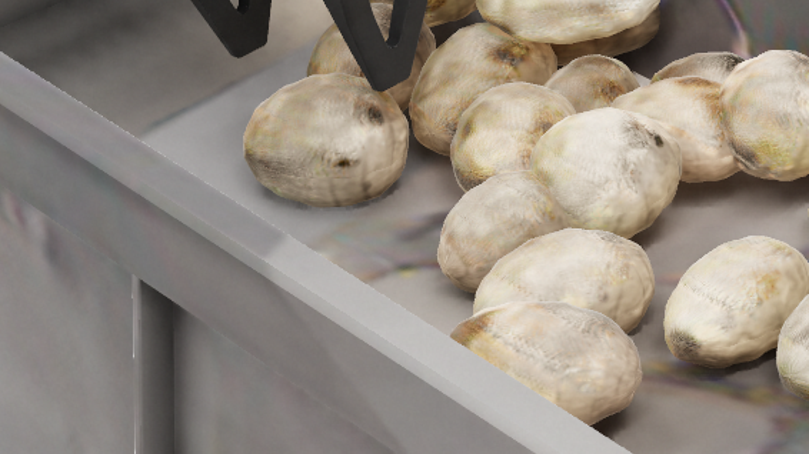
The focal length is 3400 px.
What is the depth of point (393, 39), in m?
1.117
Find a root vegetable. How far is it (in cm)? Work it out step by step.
Pixel: (329, 166)
Edge pixels: (242, 140), (408, 140)
Apparent size = 408 - 242 = 166 px
Physical size: about 5.6 cm
Depth = focal length * physical size / apparent size = 3400 * 5.6 / 166 = 114.7 cm
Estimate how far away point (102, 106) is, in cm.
121.7
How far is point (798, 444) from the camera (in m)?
1.041
